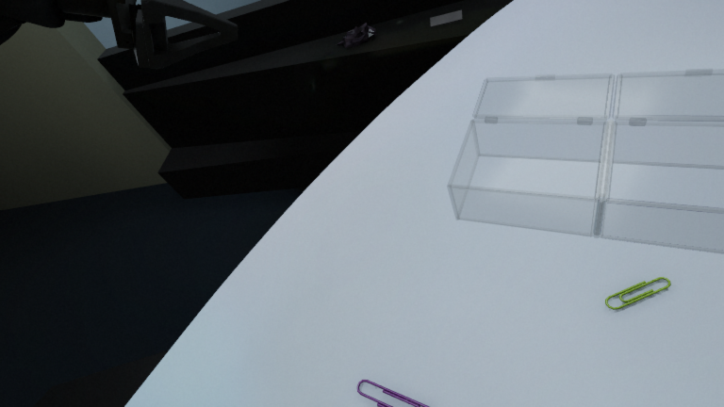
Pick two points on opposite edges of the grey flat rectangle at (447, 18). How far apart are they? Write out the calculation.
Actual span ~ 7.9 cm
Opposite edges: (431, 22), (461, 15)
Apparent span = sqrt((461 - 431)**2 + (22 - 15)**2) = 31 px
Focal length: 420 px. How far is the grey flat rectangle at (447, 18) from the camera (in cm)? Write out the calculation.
Depth = focal length * actual span / apparent span = 420 * 7.9 / 31 = 107.0 cm
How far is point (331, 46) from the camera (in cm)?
119.7
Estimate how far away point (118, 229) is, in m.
1.729
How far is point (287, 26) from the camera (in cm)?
123.5
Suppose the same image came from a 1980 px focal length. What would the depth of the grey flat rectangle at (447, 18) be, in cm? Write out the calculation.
Depth = focal length * actual span / apparent span = 1980 * 7.9 / 31 = 504.6 cm
